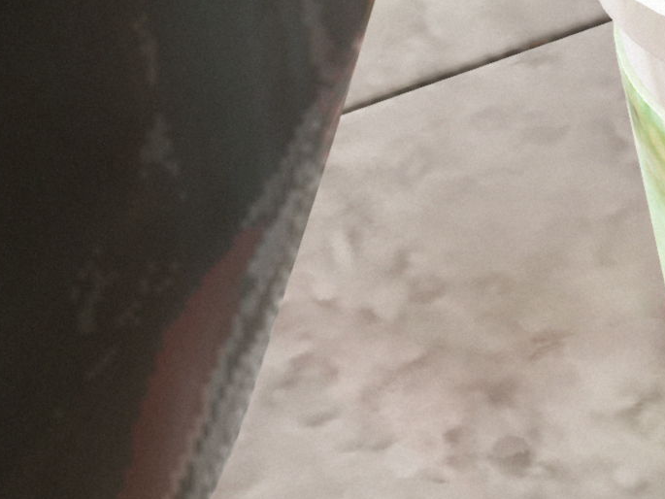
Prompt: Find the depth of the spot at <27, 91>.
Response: 258 mm

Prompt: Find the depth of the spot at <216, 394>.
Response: 302 mm

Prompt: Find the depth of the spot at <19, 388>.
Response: 273 mm

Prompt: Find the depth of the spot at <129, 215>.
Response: 274 mm

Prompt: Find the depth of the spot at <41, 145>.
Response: 262 mm

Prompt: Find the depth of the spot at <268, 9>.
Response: 276 mm

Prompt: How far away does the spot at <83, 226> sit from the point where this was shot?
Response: 270 mm

